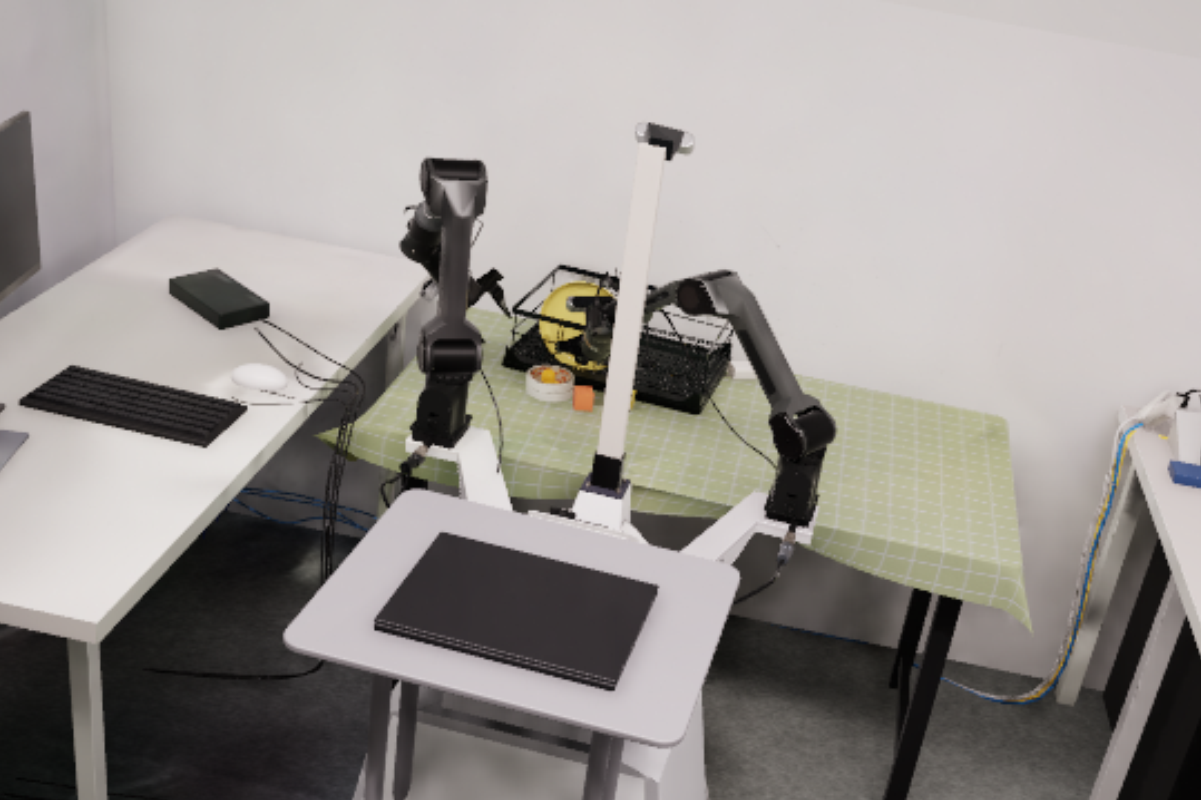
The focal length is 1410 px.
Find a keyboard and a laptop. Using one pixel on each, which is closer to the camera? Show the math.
Keyboard: at (157, 411), depth ≈ 228.6 cm
Laptop: at (504, 613), depth ≈ 183.2 cm
Depths: 183.2 < 228.6
Answer: laptop
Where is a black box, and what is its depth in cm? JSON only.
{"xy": [197, 288], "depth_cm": 268.5}
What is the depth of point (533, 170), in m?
2.928
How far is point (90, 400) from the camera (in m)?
2.278
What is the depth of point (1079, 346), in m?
2.936
